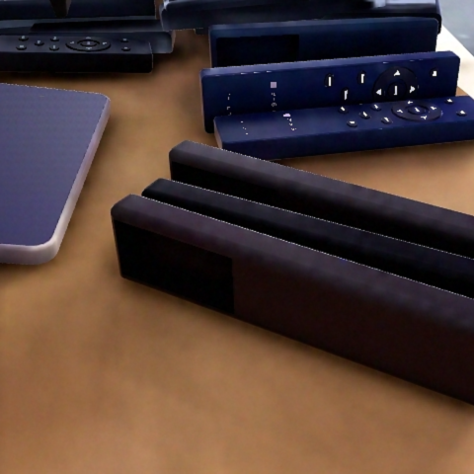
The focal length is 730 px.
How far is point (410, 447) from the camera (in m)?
0.226
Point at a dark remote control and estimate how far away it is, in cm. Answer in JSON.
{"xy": [461, 348], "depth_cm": 22.8}
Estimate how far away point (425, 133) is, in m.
0.396
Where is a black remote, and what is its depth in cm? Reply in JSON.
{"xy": [134, 56], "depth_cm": 47.2}
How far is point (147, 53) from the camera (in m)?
0.474
